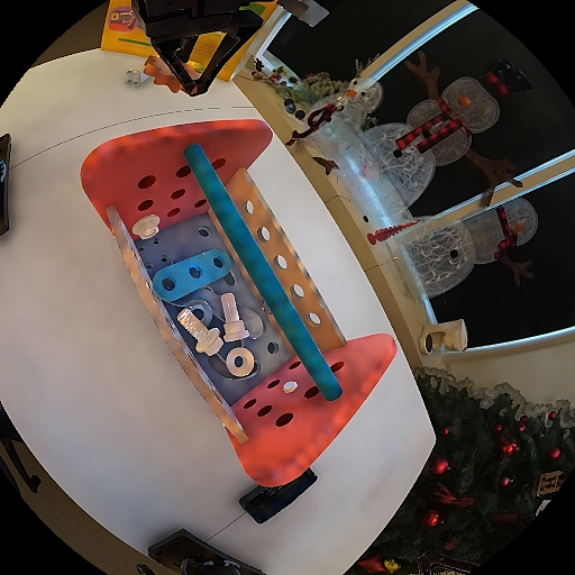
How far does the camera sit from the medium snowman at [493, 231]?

Around 73.9 cm

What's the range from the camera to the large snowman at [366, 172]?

Around 98.1 cm

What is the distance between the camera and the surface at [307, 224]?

Around 39.1 cm

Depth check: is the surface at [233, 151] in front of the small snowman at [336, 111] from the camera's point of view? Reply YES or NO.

YES

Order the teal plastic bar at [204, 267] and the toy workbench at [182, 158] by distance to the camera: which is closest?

The toy workbench

